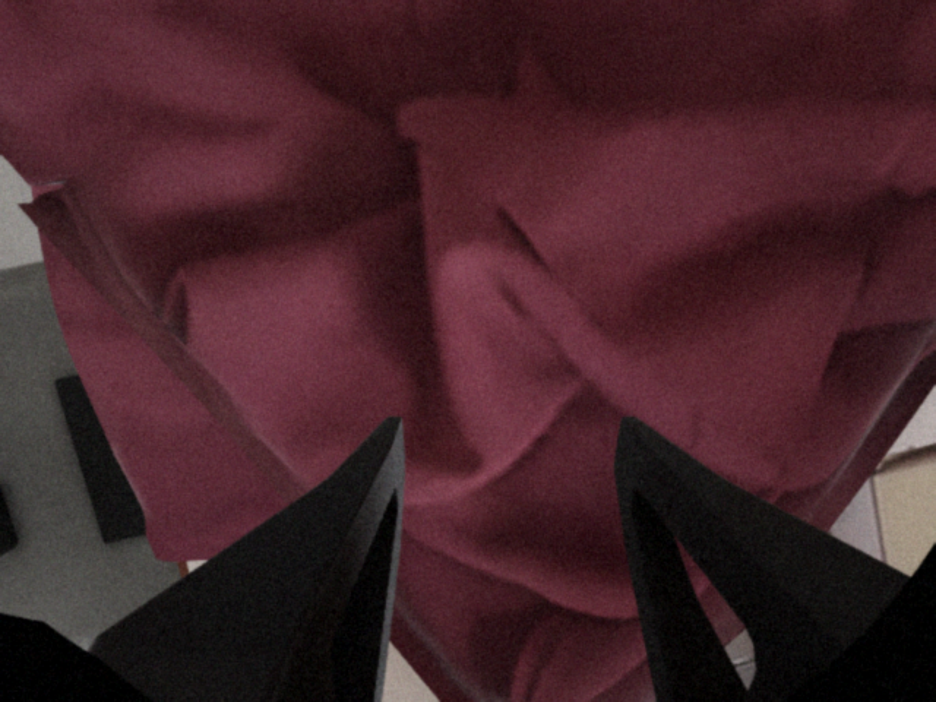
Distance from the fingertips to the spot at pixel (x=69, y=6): 13.4 cm.
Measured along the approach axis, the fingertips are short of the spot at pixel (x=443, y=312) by 2.8 cm.
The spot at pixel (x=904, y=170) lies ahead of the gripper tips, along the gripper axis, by 5.1 cm.
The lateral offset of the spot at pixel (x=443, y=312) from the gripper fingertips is 1.4 cm to the left.
